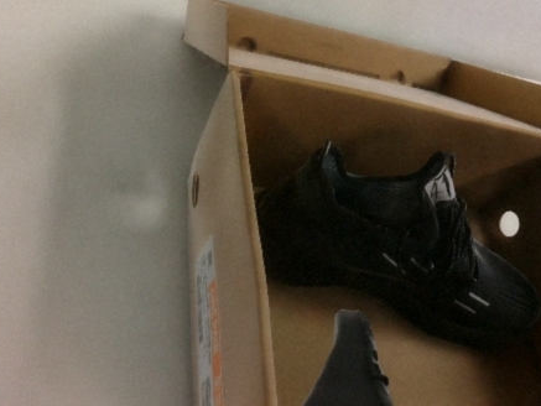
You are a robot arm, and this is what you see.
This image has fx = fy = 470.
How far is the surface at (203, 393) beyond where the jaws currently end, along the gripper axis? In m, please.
0.13 metres
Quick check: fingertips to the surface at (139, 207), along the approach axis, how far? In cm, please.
24 centimetres
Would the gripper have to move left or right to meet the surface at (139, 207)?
Left
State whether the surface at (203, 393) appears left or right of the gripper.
Left
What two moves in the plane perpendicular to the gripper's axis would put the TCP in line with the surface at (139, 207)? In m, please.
Left: 0.16 metres, down: 0.04 metres
